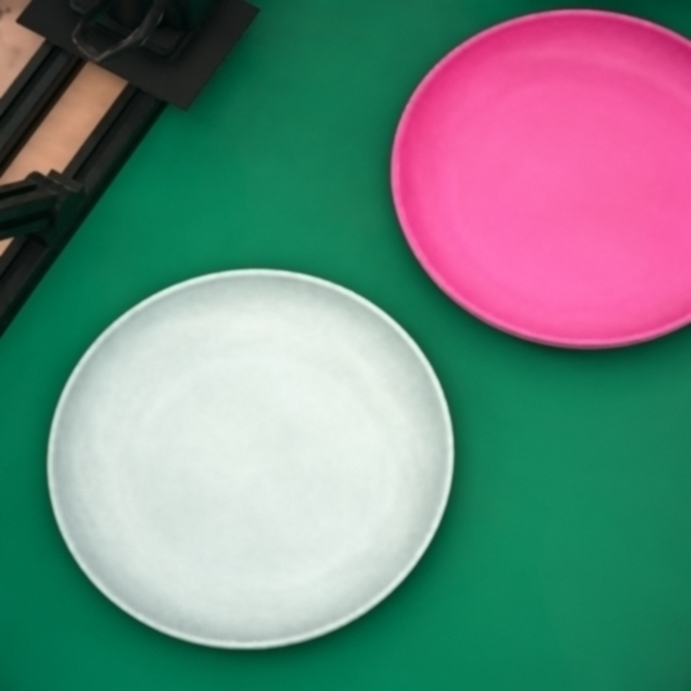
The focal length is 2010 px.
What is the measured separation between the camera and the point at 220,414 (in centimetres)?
101.1

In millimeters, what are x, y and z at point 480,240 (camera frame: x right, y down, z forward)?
(70, -55, 1048)

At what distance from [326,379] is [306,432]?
3.0 cm

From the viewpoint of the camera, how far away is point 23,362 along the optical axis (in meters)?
1.03

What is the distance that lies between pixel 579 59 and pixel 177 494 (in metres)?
0.32

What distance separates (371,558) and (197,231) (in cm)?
20.7

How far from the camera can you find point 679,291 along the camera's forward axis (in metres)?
1.03

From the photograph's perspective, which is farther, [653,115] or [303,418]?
[653,115]

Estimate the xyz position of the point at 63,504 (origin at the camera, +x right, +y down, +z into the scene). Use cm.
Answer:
(-13.7, 7.7, 97.3)

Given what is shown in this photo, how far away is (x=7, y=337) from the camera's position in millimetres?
1038

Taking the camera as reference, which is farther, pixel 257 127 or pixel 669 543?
pixel 257 127

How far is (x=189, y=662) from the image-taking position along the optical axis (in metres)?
0.96

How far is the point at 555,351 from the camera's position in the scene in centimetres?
102.7

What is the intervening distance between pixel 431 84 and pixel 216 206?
131mm

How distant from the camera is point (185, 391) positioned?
1.02 m

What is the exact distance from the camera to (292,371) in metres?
1.02
